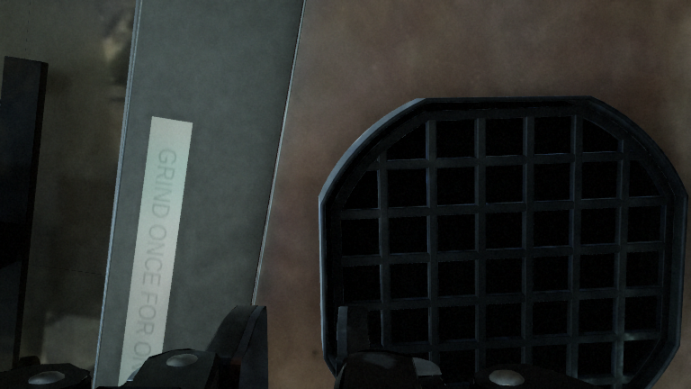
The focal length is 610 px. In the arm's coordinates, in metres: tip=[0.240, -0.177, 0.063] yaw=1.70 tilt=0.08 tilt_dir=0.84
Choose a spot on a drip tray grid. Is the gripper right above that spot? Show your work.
Drip tray grid: pixel (433, 256)
Where the gripper would land: (305, 267)
Error right in the image ≈ 0.037 m
Error up in the image ≈ 0.013 m
Image right, in the arm's axes = (cos(yaw), sin(yaw)) = (cos(1.70), sin(1.70)) = (-0.129, 0.992)
Image up, in the arm's axes = (-sin(yaw), cos(yaw)) = (-0.992, -0.129)
Move = error right × image right + error up × image up = 0.037 × (-0.129, 0.992) + 0.013 × (-0.992, -0.129) = (-0.018, 0.035) m
Goal = tip + move = (0.240, -0.177) + (-0.018, 0.035) = (0.222, -0.142) m
Length of the move = √((-0.018)² + 0.035²) = 0.039 m
Lined up (within 0.02 m)? 0.039 ≥ 0.02, so no
